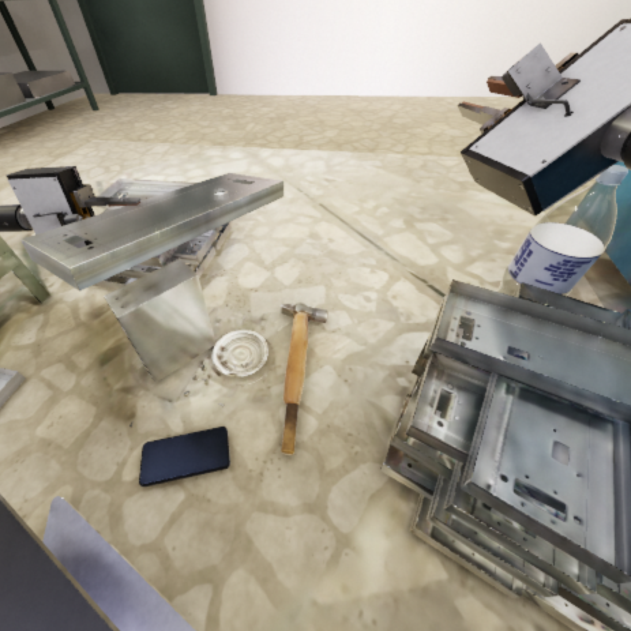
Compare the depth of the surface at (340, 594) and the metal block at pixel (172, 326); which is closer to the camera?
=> surface at (340, 594)
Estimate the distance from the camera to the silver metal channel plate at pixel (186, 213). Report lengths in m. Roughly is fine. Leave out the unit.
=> 0.41
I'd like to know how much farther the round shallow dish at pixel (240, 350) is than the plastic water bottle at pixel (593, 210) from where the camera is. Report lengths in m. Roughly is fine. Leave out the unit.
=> 0.15
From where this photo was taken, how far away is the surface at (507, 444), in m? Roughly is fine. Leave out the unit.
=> 0.43
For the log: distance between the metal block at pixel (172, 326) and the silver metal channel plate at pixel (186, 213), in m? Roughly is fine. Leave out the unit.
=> 0.26
